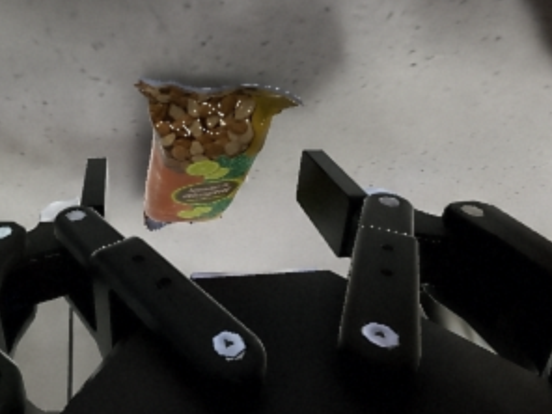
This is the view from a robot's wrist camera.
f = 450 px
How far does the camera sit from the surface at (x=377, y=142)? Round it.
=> The camera is 9 in from the surface at (x=377, y=142).
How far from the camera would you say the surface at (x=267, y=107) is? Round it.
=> 6 in, roughly.
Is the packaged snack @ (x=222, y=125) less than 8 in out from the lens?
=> Yes.
